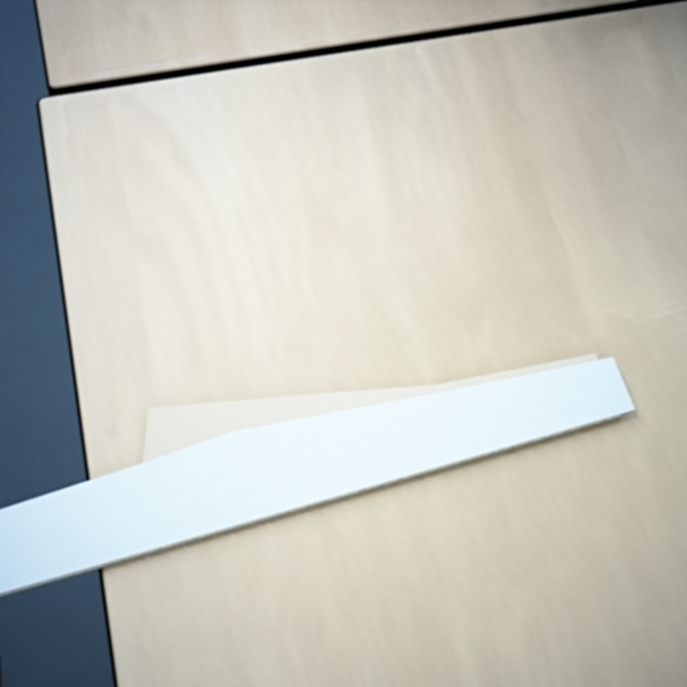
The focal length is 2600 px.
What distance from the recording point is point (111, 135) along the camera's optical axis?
1120 mm

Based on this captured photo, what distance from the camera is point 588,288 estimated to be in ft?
3.461

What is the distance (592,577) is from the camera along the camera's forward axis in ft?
3.151

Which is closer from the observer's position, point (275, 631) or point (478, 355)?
point (275, 631)

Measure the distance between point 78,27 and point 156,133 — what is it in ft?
0.260

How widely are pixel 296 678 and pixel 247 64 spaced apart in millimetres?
328

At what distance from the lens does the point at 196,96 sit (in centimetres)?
113.5

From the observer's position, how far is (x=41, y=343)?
79.86 inches

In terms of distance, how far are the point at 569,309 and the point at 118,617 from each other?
0.228 meters

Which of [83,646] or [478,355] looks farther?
[83,646]

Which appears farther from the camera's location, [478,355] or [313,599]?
[478,355]

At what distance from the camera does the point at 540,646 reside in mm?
941

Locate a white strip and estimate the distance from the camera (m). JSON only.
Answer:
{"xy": [333, 450], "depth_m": 0.999}

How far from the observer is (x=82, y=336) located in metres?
1.045

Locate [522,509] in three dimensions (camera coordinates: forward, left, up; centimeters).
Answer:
(98.2, -6.8, -6.3)

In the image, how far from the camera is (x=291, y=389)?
102.4 centimetres

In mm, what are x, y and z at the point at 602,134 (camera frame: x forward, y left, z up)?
(1113, -111, 90)

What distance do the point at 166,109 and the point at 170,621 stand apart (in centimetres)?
27.1
